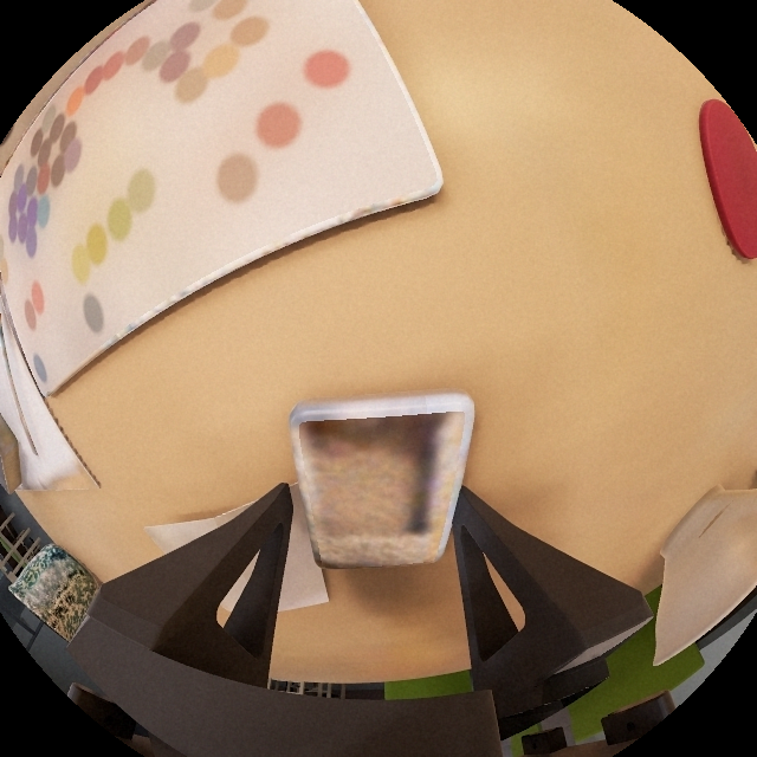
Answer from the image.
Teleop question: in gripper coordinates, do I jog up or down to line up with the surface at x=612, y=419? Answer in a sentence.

Shift up.

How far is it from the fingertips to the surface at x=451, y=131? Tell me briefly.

About 122 mm.

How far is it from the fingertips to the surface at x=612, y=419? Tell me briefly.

About 104 mm.

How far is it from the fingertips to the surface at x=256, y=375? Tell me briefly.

About 60 mm.

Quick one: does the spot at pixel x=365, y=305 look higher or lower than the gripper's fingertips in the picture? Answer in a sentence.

The spot at pixel x=365, y=305 is higher in the picture.

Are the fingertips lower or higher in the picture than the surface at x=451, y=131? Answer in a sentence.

In the picture, the fingertips appear lower than the surface at x=451, y=131.

